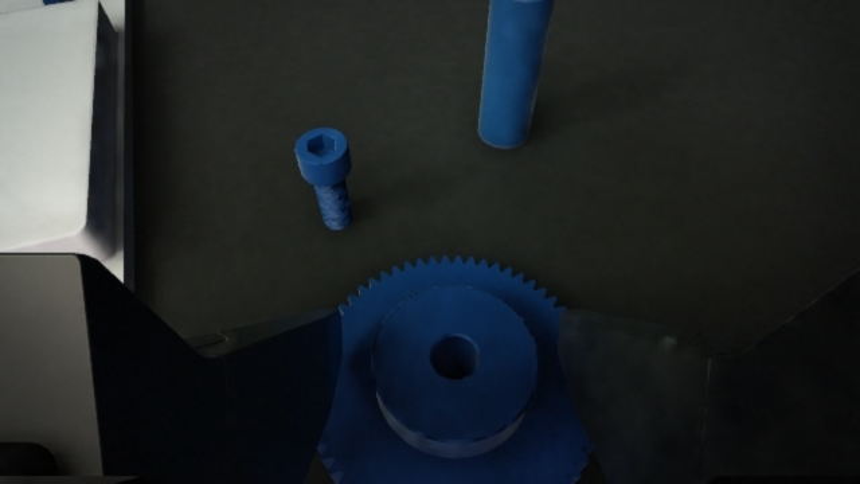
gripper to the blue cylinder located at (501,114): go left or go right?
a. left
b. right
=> b. right
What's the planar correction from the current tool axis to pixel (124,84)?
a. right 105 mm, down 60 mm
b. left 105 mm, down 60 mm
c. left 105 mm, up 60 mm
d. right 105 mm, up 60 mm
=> c. left 105 mm, up 60 mm
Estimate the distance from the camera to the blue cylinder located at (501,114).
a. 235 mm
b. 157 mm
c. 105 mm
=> b. 157 mm
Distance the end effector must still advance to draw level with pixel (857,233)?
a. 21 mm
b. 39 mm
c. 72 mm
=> b. 39 mm
